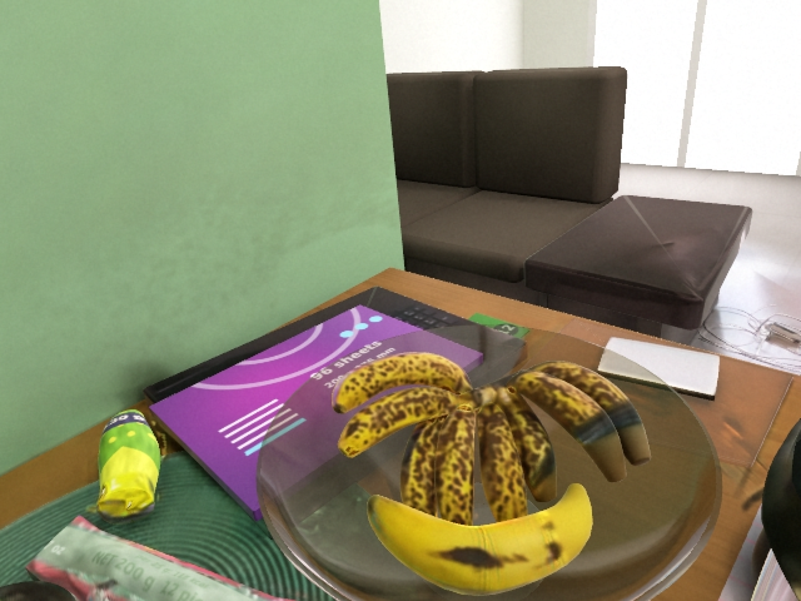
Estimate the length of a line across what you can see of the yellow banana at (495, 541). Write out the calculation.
Real size ≈ 13.1 cm
Endpoints: (385, 547), (589, 536)
Size in the image = √((589 − 385)² + (547 − 536)²) = 204 px
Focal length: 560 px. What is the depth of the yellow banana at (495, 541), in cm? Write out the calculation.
Distance from the camera = focal length × real size / size in the image = 560 × 13.1 / 204 = 36.0 cm
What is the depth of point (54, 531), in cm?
46.9
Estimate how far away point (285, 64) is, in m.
0.686
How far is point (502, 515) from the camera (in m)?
0.383
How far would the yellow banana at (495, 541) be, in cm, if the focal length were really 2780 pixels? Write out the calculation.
Distance from the camera = focal length × real size / size in the image = 2780 × 13.1 / 204 = 178.5 cm
